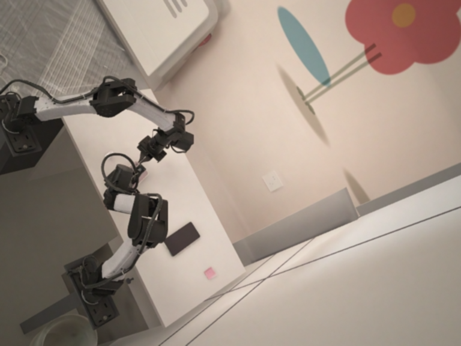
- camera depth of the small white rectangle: 2.03 m
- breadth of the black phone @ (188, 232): 0.07 m
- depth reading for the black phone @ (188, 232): 1.67 m
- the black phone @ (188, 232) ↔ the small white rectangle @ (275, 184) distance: 0.56 m
